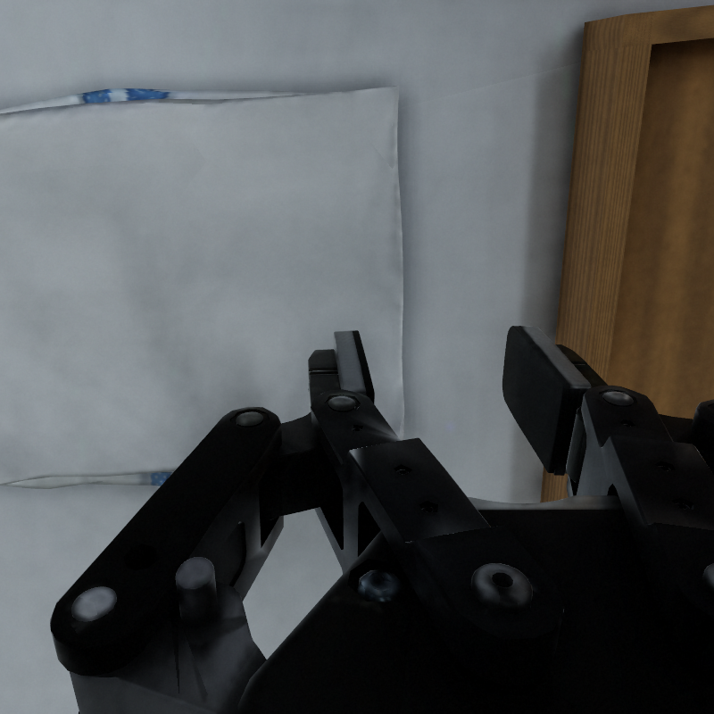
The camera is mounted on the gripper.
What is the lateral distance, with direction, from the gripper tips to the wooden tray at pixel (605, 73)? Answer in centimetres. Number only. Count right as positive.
5.4
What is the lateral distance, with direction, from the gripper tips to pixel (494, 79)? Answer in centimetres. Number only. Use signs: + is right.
2.8
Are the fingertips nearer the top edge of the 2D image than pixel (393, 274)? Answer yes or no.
No
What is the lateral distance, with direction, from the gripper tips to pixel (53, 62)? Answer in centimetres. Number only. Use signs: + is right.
-11.2
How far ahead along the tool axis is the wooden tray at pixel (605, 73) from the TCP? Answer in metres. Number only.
0.045
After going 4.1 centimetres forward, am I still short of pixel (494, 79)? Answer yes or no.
Yes
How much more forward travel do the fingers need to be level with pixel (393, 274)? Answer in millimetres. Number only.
56
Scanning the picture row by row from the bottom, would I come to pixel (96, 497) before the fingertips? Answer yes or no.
Yes
